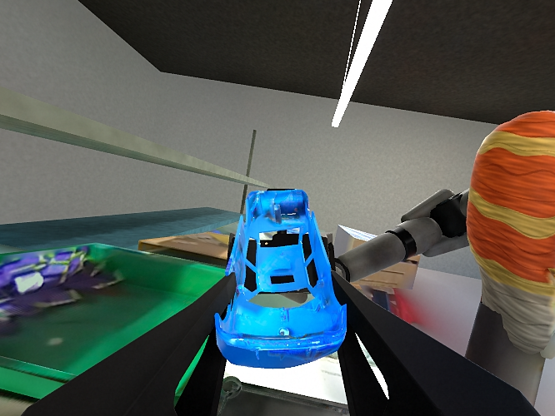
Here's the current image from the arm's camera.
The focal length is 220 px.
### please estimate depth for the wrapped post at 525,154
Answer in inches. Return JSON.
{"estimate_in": 4.2}

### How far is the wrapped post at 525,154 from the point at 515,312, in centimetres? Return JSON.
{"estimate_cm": 8.2}

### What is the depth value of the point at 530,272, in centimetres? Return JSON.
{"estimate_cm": 10.5}

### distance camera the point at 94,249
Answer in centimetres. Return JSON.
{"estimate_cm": 61.3}

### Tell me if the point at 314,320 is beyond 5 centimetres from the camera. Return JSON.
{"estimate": true}

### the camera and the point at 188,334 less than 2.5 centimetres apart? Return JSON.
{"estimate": false}

